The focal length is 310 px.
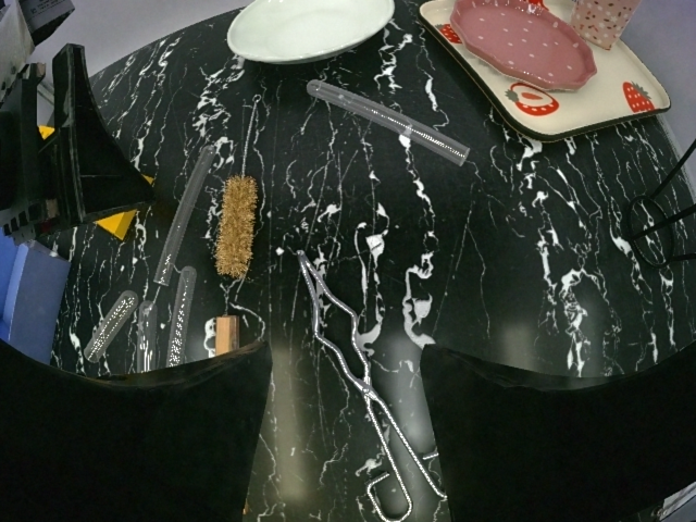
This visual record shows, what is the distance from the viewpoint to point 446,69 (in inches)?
11.36

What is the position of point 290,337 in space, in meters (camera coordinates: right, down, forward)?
(-0.045, 0.061, 0.238)

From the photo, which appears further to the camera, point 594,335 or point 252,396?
point 594,335

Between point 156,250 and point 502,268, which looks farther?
point 156,250

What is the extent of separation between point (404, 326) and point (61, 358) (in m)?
0.41

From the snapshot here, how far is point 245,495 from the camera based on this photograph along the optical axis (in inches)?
2.84

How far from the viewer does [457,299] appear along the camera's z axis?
0.23 m

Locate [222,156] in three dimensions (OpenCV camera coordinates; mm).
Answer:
(-130, -109, 292)

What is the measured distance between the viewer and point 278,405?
225 mm

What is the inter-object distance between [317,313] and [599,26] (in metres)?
0.54

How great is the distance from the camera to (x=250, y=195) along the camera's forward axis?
26.1 cm

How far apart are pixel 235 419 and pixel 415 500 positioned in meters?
0.21

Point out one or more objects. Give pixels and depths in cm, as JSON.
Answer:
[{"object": "black tripod stand", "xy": [688, 211], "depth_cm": 12.5}, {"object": "short clear glass tube", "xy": [97, 345], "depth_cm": 23.9}, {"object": "brown test tube brush", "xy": [234, 252], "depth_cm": 24.4}, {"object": "pink round plate", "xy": [518, 46], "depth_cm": 27.7}]

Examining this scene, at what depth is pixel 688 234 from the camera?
0.20 m

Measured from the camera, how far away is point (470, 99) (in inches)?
10.81

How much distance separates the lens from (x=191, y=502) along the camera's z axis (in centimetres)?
4.7

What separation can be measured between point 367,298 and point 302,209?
0.310ft

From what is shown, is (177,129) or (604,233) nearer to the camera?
(604,233)
